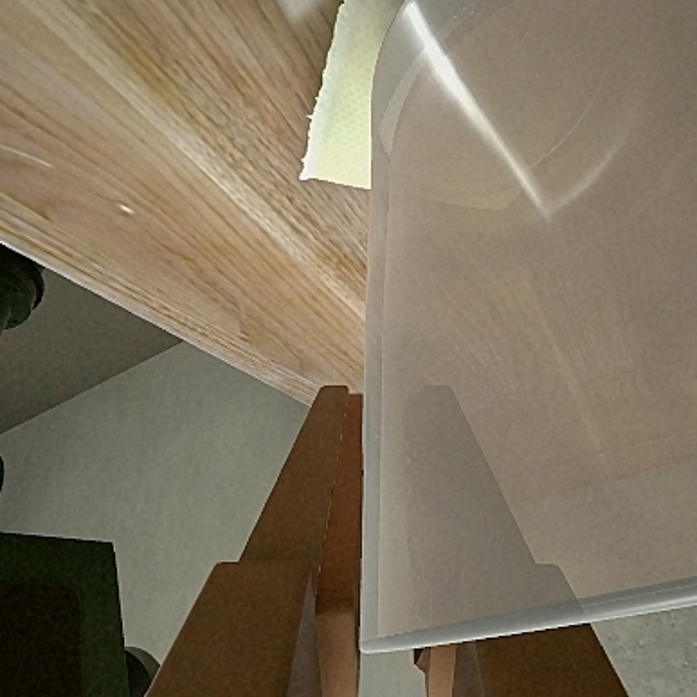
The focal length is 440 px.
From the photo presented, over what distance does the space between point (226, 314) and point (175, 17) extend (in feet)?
0.539

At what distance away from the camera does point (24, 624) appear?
0.329 m

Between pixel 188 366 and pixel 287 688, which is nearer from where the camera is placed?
pixel 287 688

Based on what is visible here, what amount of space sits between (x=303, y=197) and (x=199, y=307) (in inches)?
4.15

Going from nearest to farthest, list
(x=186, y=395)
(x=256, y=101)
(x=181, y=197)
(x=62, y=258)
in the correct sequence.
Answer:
(x=256, y=101) → (x=181, y=197) → (x=62, y=258) → (x=186, y=395)

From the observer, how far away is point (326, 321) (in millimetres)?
305

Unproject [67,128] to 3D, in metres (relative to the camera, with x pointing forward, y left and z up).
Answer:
(0.182, 0.111, 0.088)

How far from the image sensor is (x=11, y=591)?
338mm

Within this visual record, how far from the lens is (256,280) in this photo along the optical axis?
0.264 metres

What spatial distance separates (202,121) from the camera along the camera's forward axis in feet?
0.601

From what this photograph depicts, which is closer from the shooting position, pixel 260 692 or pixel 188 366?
pixel 260 692

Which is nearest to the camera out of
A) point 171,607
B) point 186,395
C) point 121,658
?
point 121,658

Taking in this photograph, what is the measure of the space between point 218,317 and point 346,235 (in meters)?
0.105

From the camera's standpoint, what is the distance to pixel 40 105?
0.174 metres

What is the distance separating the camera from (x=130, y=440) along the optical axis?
1.675 meters

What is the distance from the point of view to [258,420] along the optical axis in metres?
1.372

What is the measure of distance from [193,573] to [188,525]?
140 millimetres

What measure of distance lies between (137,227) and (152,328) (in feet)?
5.223

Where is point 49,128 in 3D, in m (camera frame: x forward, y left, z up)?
(0.181, 0.118, 0.087)

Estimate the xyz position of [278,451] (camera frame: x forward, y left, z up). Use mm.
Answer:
(1281, 197, -292)

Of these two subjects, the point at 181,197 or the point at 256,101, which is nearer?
the point at 256,101

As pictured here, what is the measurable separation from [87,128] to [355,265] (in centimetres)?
14.0

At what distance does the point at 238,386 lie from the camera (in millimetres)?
1484
